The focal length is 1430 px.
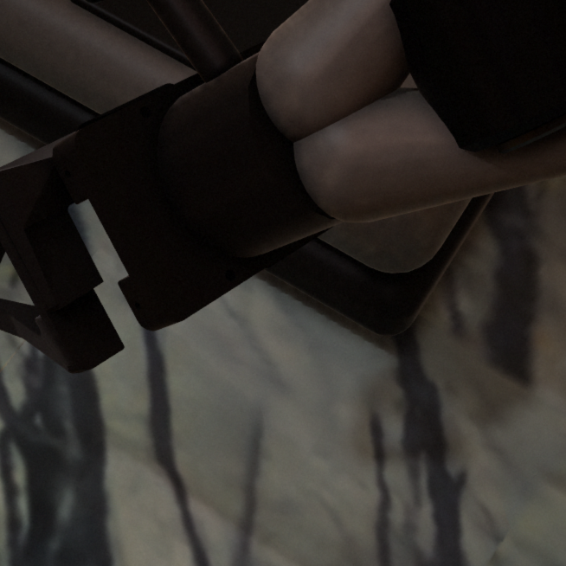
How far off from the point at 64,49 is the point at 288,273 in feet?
0.81

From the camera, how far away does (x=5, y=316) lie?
47.9 centimetres

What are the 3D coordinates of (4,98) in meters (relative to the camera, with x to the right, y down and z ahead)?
(-0.228, -0.151, 1.171)

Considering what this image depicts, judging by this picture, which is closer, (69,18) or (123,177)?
(123,177)

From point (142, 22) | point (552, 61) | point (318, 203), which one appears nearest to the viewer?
point (552, 61)

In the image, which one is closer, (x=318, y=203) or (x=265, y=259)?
(x=318, y=203)

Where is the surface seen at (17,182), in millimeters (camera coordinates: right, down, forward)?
(-79, -30, 427)

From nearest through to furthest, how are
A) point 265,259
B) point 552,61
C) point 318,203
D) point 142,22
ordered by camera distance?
point 552,61
point 318,203
point 265,259
point 142,22

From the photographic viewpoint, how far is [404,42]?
40.0 centimetres

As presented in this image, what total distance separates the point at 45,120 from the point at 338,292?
0.28 m

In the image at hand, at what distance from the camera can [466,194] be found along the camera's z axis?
412 mm

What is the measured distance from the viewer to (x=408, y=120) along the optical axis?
404mm

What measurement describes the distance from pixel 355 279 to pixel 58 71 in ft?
0.92

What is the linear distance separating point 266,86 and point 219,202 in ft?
0.13

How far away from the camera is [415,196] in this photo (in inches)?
16.12

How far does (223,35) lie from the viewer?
440 mm

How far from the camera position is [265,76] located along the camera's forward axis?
409 mm

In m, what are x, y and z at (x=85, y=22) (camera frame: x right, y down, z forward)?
(-0.150, -0.198, 1.090)

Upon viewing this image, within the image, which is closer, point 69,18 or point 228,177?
point 228,177

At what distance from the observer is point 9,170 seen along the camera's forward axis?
16.78 inches

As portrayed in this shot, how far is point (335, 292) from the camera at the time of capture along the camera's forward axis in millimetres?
1128

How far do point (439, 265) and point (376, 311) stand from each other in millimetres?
64

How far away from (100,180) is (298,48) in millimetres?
72
